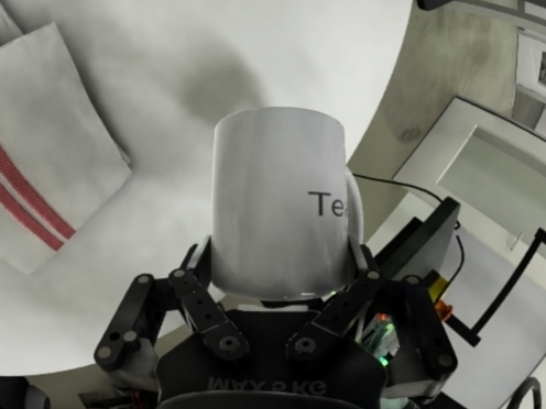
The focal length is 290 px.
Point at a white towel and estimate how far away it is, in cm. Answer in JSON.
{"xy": [11, 192], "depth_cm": 11.9}
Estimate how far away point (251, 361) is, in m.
0.088
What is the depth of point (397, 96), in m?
1.612
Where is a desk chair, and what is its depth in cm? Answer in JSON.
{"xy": [36, 393], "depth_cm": 45.2}
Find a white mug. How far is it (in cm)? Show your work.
Pixel: (281, 228)
Edge pixels: (287, 106), (287, 301)
Span in the image = 301 − 106 = 195 px
True span ≈ 9.5 cm
Distance from the camera = focal length × true span / span in the image = 290 × 9.5 / 195 = 14.1 cm
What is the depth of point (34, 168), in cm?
13.1
